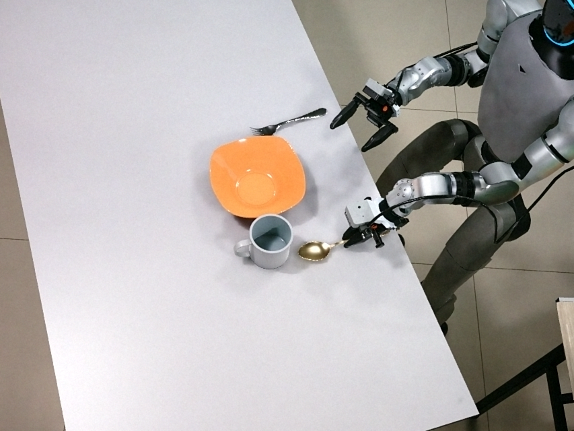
Hey, how wide's the grey cup, in m? Tell me briefly.
Answer: Around 0.09 m across.
What is the distance between the camera and the orange bowl, in m? Tell me briefly.
Answer: Somewhere near 1.66 m.
Looking at this photo, what's the depth of the gold spoon, in m? Tell me briefly.
Answer: 1.57 m or so.
How far do you reckon the orange bowl at <239, 172> is from the grey cup at <262, 243>, in m? Tell me briefly.
Answer: Roughly 0.17 m.
